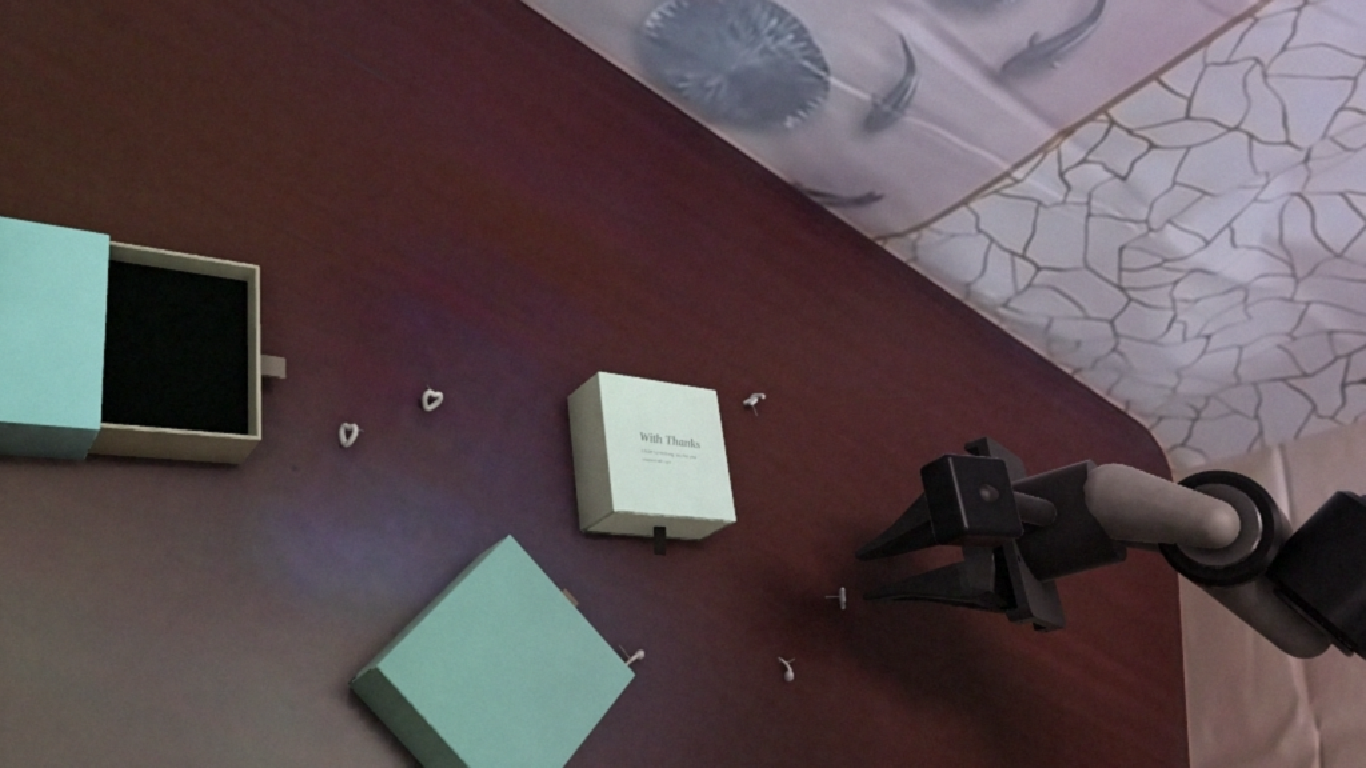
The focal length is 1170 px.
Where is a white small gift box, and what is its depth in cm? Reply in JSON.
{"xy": [648, 482], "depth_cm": 62.4}
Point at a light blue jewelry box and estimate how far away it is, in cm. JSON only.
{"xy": [102, 319], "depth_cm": 49.4}
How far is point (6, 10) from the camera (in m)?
0.565
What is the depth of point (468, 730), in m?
0.511
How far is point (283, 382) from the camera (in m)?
0.567
